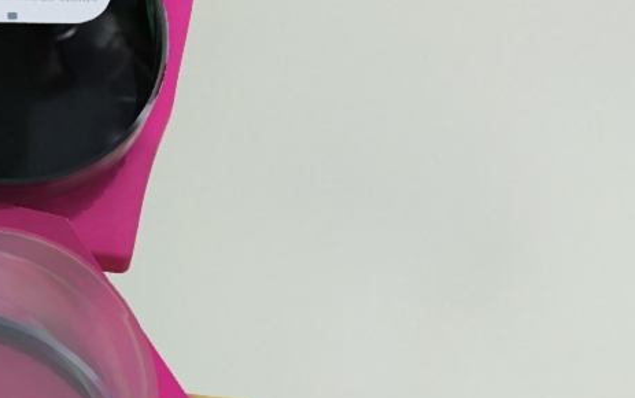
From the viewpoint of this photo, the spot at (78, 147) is 144cm away.
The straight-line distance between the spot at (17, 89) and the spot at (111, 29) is 6cm.
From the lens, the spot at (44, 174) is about 143cm away.
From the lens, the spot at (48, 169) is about 143cm away.
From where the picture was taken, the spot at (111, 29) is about 148cm away.
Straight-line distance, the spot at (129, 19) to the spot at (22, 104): 8cm.
